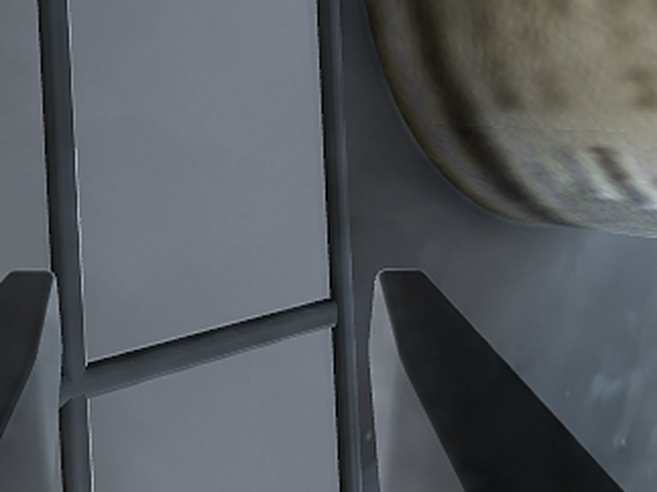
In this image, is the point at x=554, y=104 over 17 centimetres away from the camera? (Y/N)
Y
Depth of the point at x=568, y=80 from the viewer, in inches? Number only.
11.2
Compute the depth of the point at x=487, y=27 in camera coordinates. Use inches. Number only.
11.5
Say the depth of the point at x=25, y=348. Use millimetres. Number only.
100
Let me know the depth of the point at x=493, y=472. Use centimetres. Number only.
9.0
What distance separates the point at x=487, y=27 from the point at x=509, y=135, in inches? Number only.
1.2
